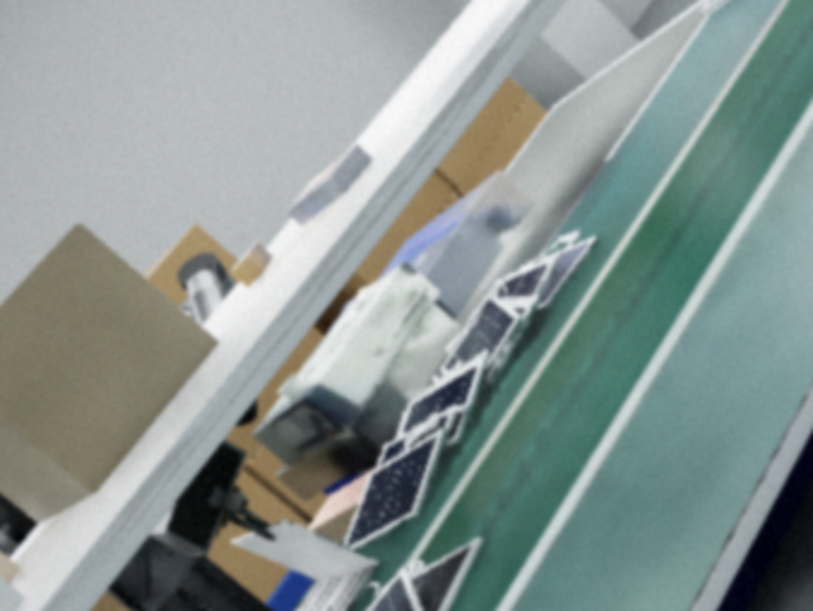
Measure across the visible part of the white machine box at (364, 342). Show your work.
Physical size ≈ 42.8 cm
Edges: (279, 459), (416, 272)
Size in pixels = √((416 − 279)² + (459 − 272)²) = 232 px
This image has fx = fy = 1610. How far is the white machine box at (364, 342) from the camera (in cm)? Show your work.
Depth = focal length × physical size ÷ size in pixels = 1610 × 42.8 ÷ 232 = 297.0 cm
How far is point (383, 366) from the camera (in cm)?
291.0
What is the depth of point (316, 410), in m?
2.804
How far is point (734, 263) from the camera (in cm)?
206.7
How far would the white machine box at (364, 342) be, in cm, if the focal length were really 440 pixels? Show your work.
Depth = focal length × physical size ÷ size in pixels = 440 × 42.8 ÷ 232 = 81.2 cm
